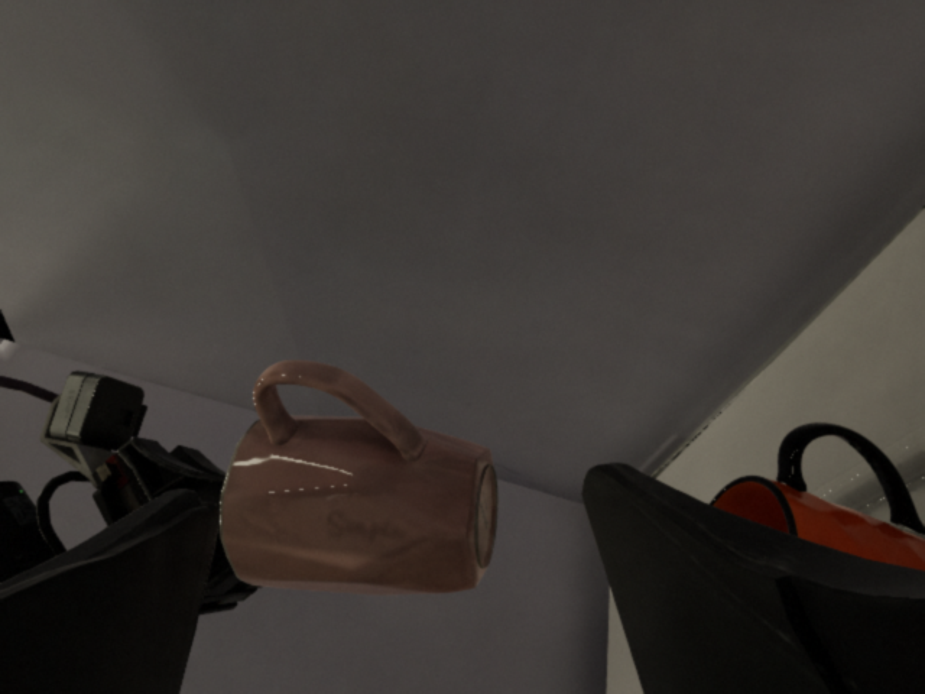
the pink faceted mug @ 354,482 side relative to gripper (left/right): left
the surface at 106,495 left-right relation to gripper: left
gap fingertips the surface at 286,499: 15.3 cm
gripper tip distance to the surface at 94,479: 28.5 cm
